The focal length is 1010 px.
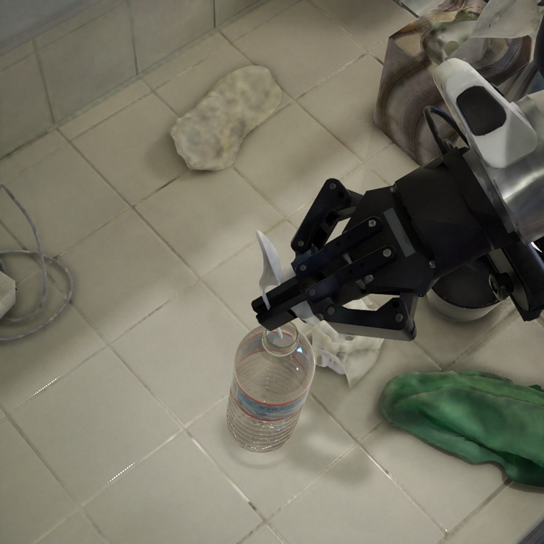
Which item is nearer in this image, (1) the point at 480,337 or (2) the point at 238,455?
(2) the point at 238,455

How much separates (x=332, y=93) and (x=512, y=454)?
452 millimetres

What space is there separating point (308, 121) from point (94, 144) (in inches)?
9.02

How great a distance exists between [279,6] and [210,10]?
0.314 ft

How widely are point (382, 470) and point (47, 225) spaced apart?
0.409 meters

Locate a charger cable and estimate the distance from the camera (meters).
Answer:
(1, 339), 0.935 meters

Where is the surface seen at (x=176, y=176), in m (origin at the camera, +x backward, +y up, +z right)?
(-1.044, 0.099, -0.099)

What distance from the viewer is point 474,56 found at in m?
0.954

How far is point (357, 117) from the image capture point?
1.092 m

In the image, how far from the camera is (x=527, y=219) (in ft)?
2.081

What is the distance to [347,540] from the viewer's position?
851 mm

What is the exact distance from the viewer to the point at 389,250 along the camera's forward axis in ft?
2.178

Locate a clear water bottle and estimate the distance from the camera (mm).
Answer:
(261, 371), 746 mm

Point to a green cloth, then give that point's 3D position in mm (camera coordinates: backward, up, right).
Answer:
(459, 414), at (-876, -124, 163)

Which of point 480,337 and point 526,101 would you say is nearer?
point 526,101

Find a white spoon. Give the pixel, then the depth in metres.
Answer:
[266,279], 0.663 metres

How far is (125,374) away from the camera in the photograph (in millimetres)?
924

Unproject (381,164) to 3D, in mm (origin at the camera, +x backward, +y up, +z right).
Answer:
(-1060, 113, 115)

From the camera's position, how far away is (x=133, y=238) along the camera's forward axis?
1002 millimetres

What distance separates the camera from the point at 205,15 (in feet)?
3.679

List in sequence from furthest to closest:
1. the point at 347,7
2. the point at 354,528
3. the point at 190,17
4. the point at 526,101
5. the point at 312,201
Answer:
the point at 347,7, the point at 190,17, the point at 312,201, the point at 354,528, the point at 526,101
